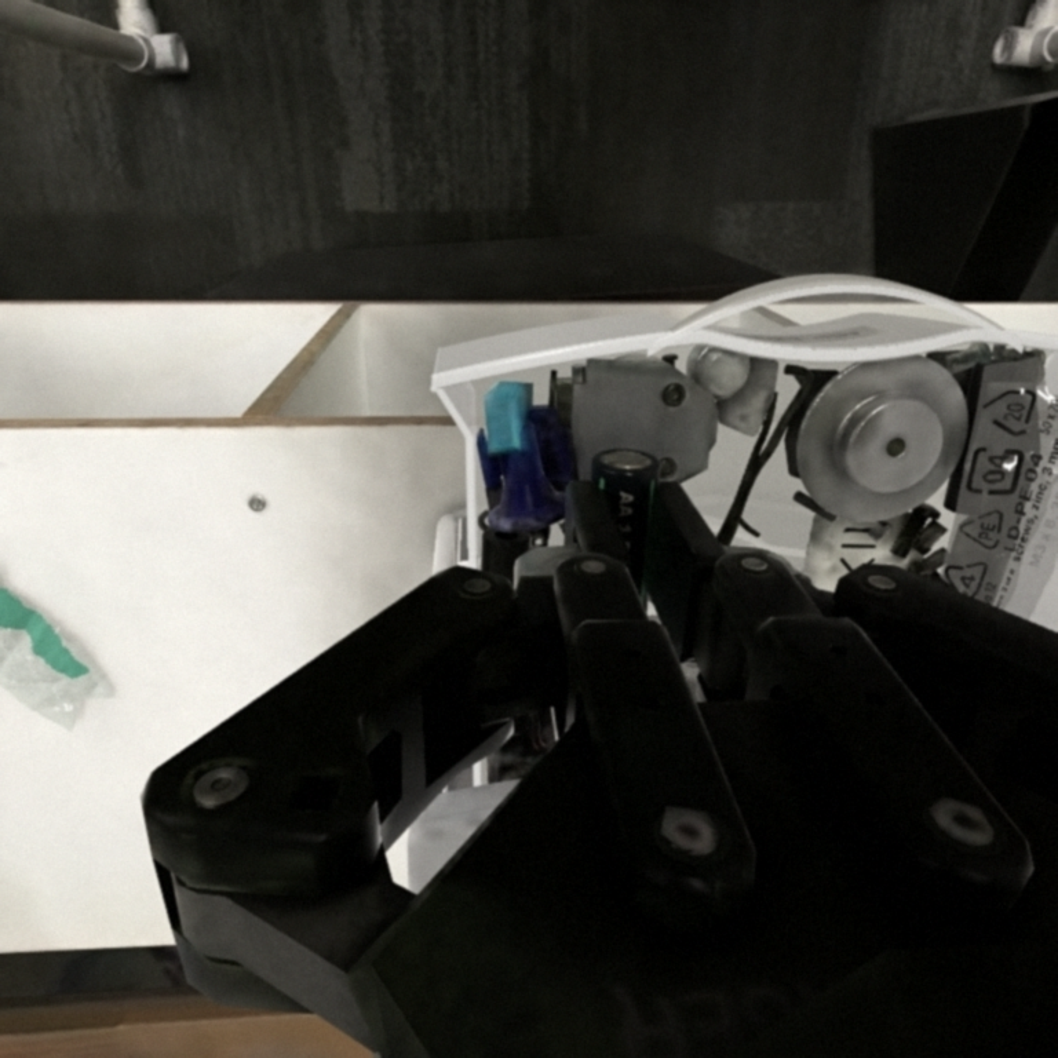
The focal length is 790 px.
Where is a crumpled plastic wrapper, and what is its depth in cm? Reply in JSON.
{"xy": [64, 671], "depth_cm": 34.0}
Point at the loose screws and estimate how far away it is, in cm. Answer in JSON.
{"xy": [922, 540], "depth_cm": 21.6}
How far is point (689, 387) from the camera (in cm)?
18.6
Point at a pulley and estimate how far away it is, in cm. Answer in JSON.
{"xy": [850, 438], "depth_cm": 19.4}
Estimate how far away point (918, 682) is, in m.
0.124
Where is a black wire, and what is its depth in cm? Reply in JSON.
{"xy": [784, 423], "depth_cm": 20.0}
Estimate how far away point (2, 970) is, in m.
1.315
